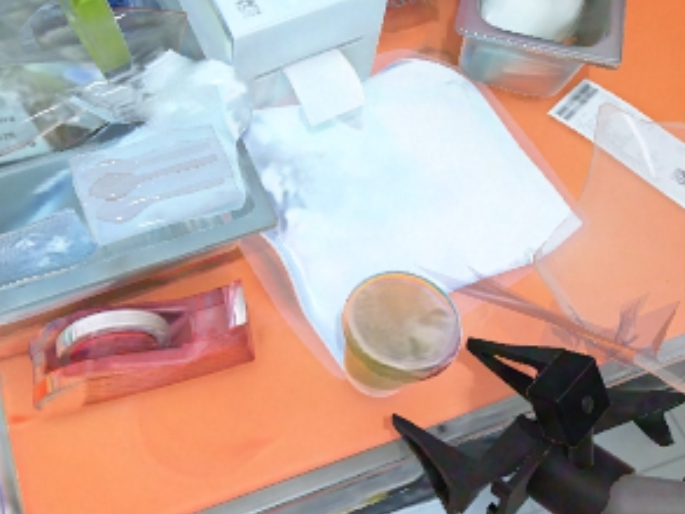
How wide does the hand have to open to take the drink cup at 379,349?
9.4cm.
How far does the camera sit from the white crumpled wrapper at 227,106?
55.5cm.
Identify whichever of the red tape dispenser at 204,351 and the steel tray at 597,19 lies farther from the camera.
The steel tray.
